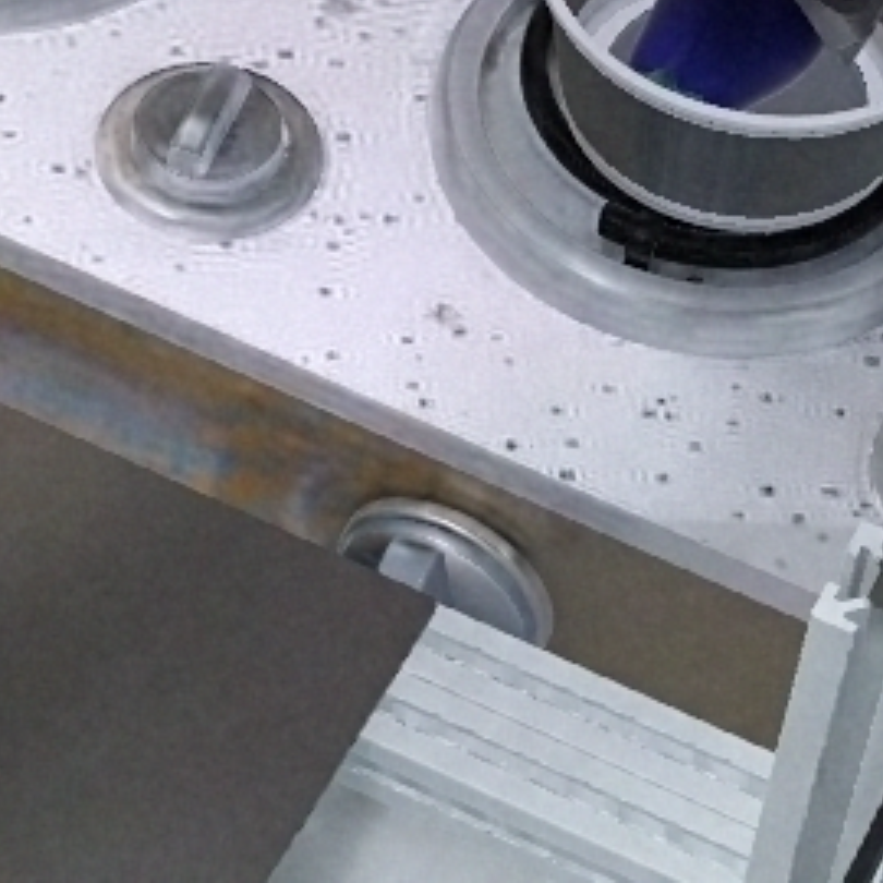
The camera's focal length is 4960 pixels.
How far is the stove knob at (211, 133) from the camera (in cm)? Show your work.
Actual size ≈ 3.6 cm
Opposite edges: (134, 155), (281, 115)
Size in pixels = √((281 - 134)² + (155 - 115)²) = 152 px
Distance = focal length × actual size / size in pixels = 4960 × 3.6 / 152 = 117.5 cm
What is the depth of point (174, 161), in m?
1.164
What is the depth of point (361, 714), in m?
1.006
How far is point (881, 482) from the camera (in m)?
1.138
